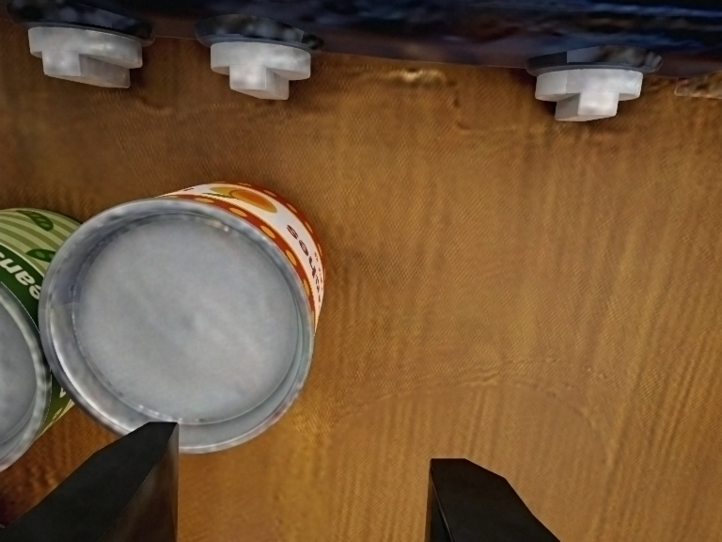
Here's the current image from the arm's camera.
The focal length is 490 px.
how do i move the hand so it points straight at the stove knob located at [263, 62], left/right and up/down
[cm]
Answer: Go 1.5 cm to the left and 8.1 cm up.
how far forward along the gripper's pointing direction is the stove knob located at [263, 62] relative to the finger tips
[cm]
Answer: 6.5 cm in the pointing direction.
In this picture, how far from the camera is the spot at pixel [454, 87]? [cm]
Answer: Close to 15.7 cm.
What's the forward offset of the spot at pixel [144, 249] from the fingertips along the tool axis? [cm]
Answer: 4.5 cm ahead.
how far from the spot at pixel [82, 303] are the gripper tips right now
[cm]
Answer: Something like 7.8 cm.
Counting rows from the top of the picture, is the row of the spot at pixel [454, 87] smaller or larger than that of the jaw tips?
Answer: The row number is smaller for the spot at pixel [454, 87].
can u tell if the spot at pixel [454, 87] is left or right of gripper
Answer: Going by the photo, right.
